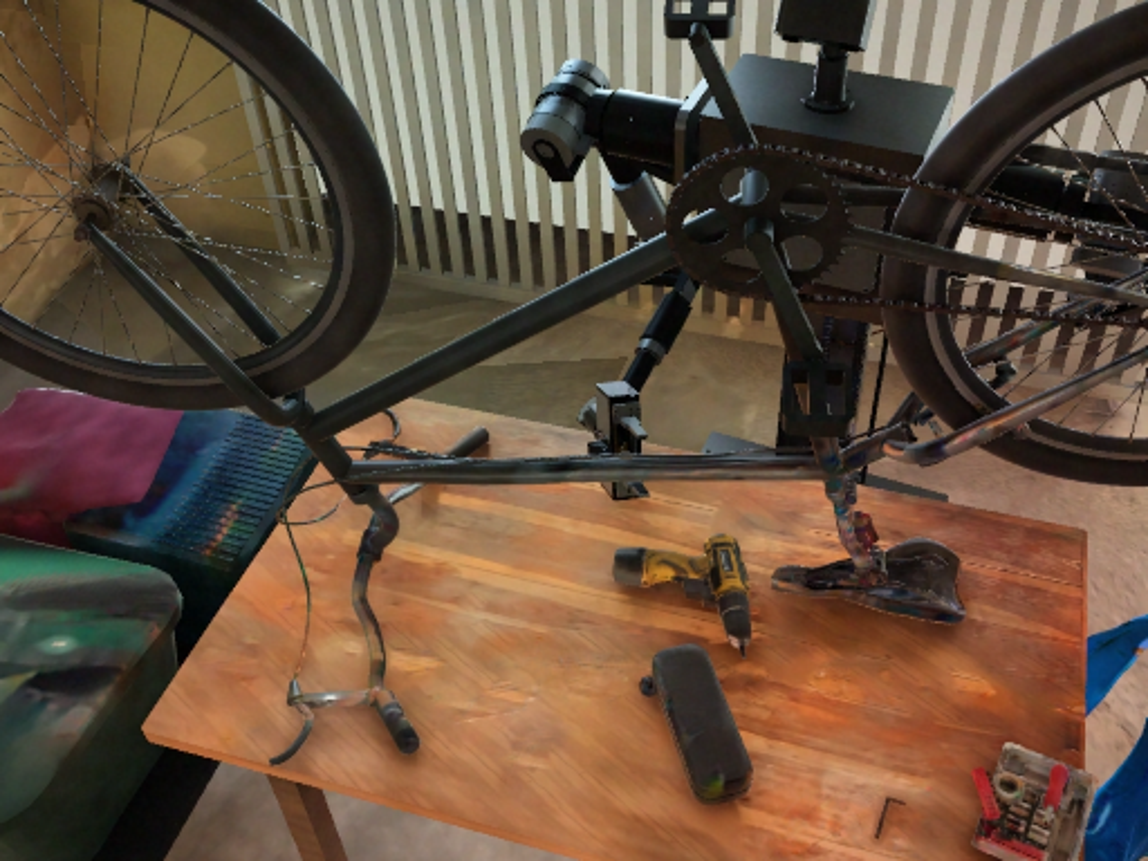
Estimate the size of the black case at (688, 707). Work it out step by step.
Real size ~ 22.4 cm
Edge pixels: (664, 647), (726, 802)
Size in the image = sqrt((726 - 664)**2 + (802 - 647)**2) = 167 px
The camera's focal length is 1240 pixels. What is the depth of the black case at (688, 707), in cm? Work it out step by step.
Distance = focal length * real size / size in the image = 1240 * 22.4 / 167 = 166.3 cm
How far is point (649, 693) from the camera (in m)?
1.662
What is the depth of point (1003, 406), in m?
1.470
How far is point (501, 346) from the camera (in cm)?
146.7
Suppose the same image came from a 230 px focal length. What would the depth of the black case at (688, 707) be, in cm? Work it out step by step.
Distance = focal length * real size / size in the image = 230 * 22.4 / 167 = 30.9 cm
